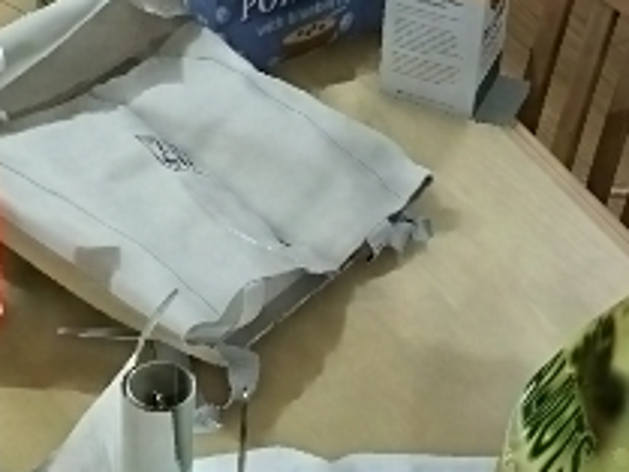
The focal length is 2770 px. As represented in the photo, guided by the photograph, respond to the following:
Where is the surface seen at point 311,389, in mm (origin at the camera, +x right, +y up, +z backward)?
(-2, -115, -2072)

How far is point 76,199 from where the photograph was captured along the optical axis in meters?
2.077

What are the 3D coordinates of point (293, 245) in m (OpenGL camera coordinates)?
(-0.016, -0.007, -2.164)

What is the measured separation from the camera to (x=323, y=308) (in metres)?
2.139

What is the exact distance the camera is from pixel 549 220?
223.3 cm

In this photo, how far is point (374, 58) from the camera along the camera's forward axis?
237.5cm

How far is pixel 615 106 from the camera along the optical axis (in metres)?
2.410

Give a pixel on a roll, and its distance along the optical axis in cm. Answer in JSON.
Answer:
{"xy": [106, 461], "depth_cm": 180.3}

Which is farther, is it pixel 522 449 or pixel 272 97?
pixel 272 97

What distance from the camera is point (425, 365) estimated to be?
2.100 meters

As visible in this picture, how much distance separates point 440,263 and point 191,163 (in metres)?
0.213

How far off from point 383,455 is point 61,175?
0.327 meters

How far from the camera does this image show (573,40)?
3.647 meters

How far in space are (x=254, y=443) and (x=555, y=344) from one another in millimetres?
259

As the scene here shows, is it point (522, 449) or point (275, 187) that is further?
point (275, 187)

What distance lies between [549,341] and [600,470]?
1.345 feet

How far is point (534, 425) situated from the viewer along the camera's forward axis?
5.847 ft
